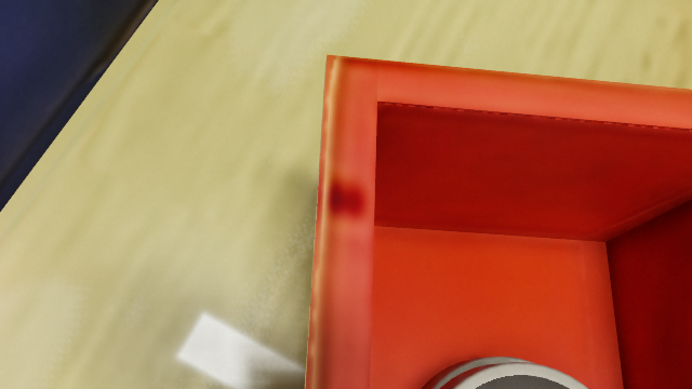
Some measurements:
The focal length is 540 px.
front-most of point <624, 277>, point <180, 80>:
Point <624, 277>
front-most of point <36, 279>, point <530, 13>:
Point <36, 279>
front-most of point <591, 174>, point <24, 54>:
Point <591, 174>
